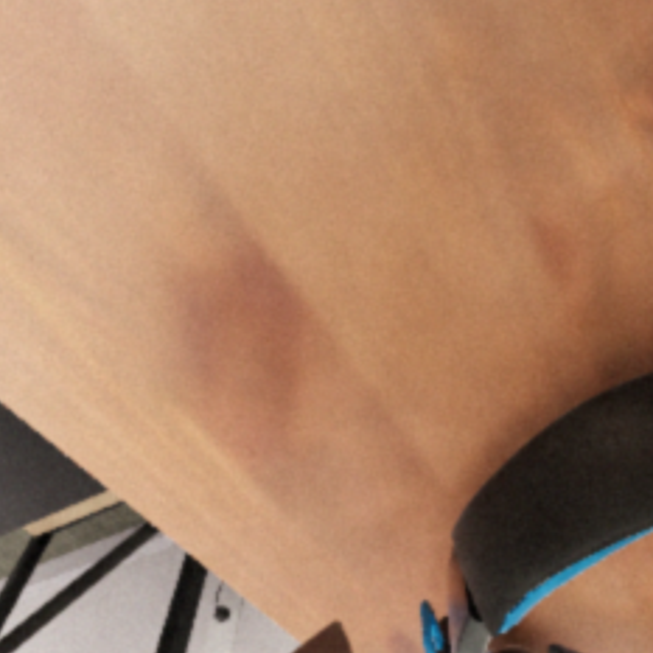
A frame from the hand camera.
### Point [525, 133] and point [343, 368]: which one is nearer to the camera?
Point [525, 133].

### Point [155, 581] and point [444, 222]: which one is nearer to the camera?
Point [444, 222].

### What depth does the camera see point [236, 166] at?
10.0 cm.

### Please tell me the depth of point [631, 371] as seen from the camera.
11.9 cm.

